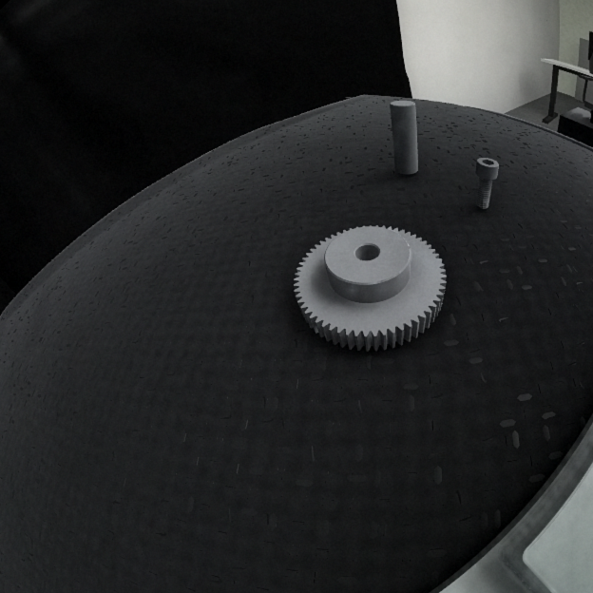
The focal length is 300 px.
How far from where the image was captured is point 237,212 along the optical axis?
20.4cm

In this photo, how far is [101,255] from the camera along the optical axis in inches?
9.06

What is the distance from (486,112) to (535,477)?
368 millimetres

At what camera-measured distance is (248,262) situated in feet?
0.53

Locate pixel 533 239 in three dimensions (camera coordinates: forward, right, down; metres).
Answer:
(0.123, 0.124, -0.032)

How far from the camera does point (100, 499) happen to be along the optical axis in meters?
0.09

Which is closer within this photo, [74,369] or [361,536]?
[361,536]

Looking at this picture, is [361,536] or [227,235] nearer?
[361,536]

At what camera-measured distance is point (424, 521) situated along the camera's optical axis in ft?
0.21

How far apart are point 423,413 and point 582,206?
7.17 inches

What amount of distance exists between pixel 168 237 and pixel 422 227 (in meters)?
0.17

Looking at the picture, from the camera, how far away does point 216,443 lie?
99 millimetres

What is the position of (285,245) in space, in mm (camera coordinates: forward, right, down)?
(164, -6, -28)

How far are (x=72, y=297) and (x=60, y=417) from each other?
111 mm

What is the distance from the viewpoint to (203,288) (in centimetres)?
15.8

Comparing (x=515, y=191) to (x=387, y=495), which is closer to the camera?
(x=387, y=495)

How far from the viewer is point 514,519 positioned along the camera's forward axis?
53mm
